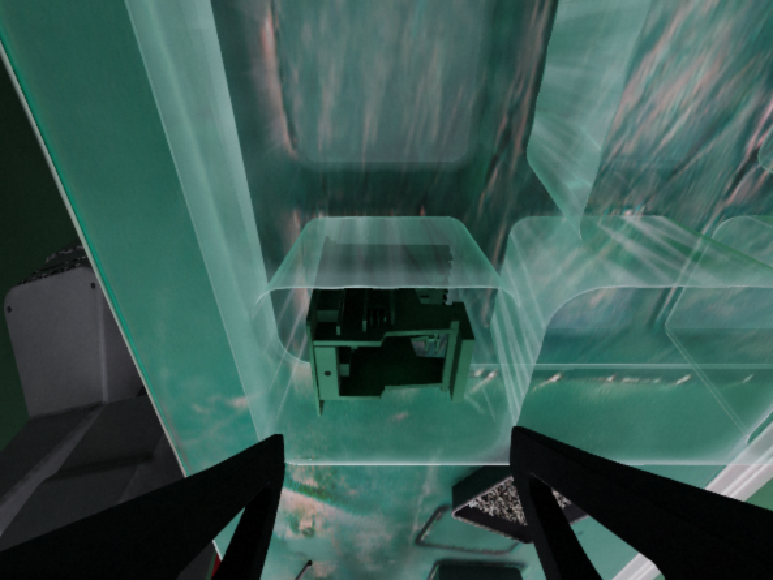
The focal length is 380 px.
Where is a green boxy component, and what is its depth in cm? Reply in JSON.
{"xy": [365, 352], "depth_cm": 16.5}
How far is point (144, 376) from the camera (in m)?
0.226
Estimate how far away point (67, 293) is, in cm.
65.5
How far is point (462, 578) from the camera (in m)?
0.363
